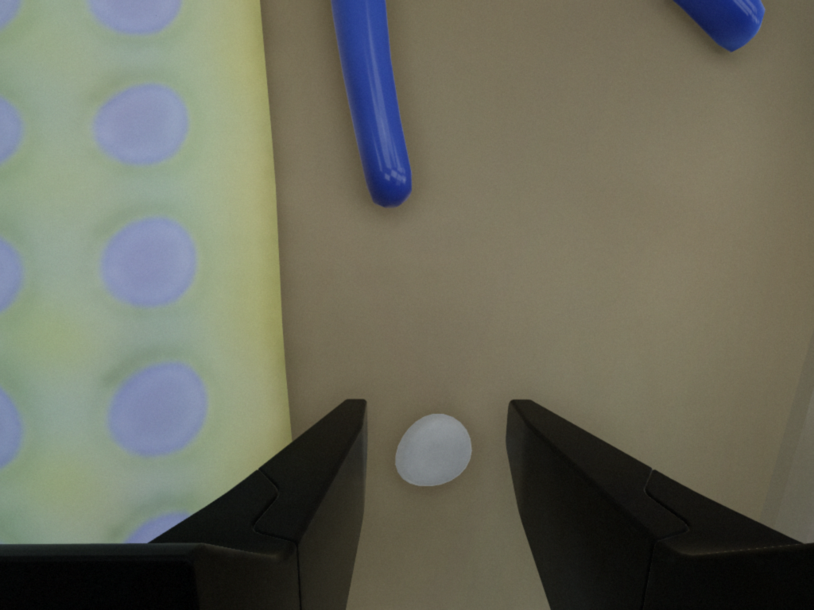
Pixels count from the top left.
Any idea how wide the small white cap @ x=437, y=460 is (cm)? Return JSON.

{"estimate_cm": 1.5}

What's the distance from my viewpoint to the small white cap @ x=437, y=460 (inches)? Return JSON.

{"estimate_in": 4.5}

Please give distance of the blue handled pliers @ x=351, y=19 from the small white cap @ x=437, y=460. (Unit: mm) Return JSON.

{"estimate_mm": 93}

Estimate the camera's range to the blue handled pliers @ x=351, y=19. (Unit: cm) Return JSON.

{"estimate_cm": 11.6}

